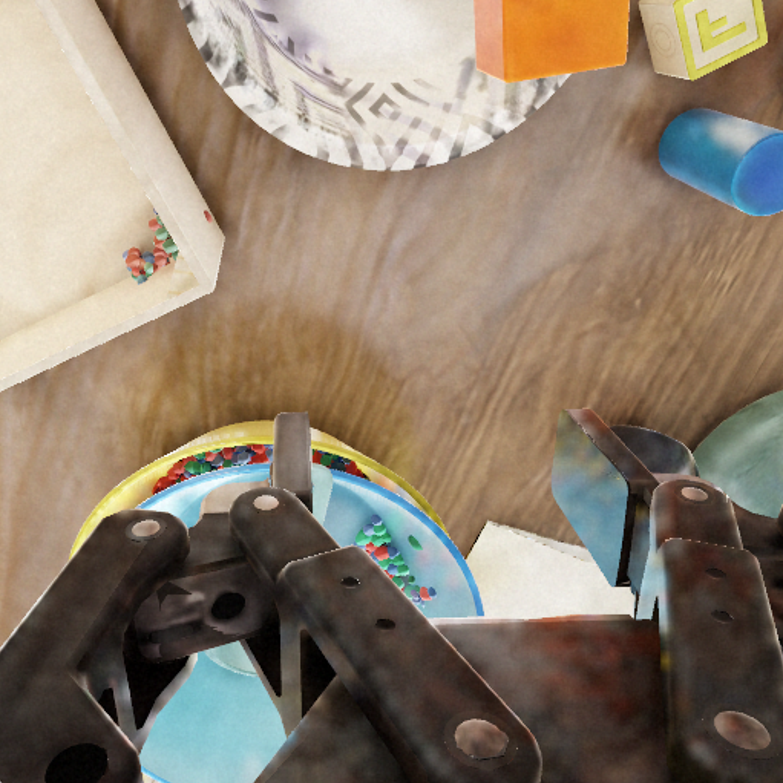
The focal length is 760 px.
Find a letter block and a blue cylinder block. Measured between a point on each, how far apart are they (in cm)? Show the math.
Letter block: at (714, 2), depth ≈ 27.0 cm
Blue cylinder block: at (722, 144), depth ≈ 28.0 cm
Gap in the image plane ≈ 4.8 cm
Depth gap = 28.0 − 27.0 = 1.0 cm
Distance = √(gap in the image plane² + depth gap²) = √(4.8² + 1.0²) = 4.9 cm
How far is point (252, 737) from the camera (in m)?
0.371
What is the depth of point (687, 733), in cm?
7.4
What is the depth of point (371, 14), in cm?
28.9
